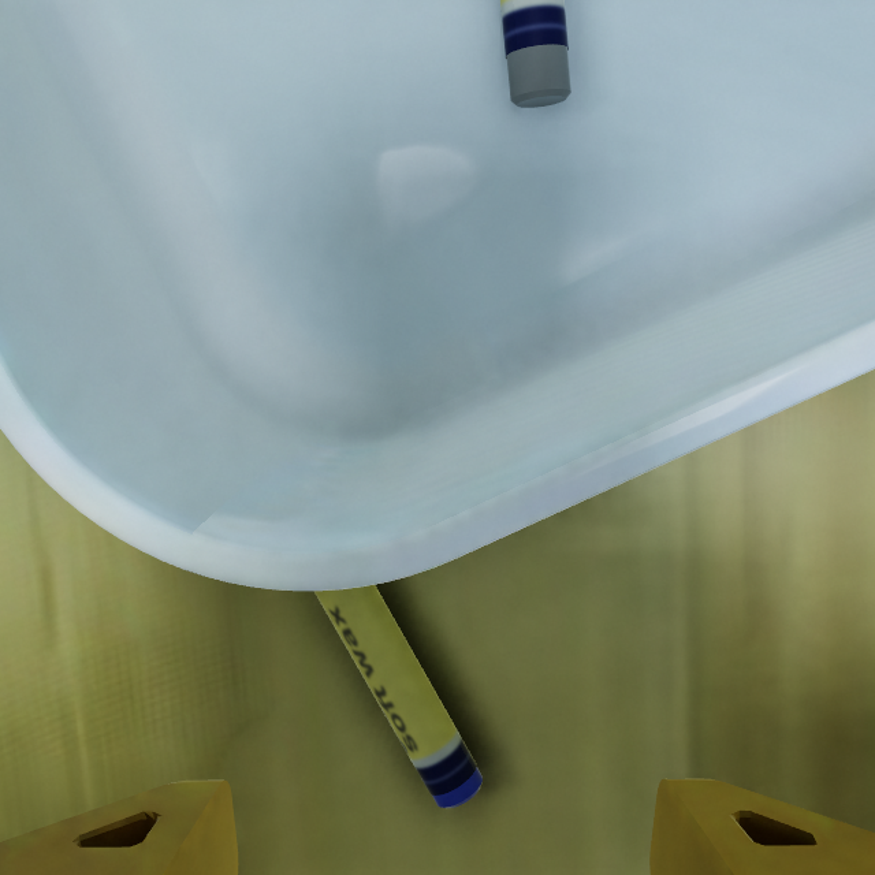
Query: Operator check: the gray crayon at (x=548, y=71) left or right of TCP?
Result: right
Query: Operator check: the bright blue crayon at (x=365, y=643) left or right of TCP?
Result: left
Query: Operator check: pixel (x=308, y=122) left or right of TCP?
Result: left
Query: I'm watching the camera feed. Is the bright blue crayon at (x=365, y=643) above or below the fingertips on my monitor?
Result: above
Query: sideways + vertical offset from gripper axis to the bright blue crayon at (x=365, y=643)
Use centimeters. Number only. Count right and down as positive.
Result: [-1.3, 3.4]
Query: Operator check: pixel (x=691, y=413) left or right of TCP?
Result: right
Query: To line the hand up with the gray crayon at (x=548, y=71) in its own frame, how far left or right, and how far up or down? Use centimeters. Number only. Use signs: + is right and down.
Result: [1.9, -6.2]
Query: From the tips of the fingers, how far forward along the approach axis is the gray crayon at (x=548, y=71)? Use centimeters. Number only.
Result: 9.3
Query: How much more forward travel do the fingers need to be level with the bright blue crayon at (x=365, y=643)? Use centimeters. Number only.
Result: 7.2
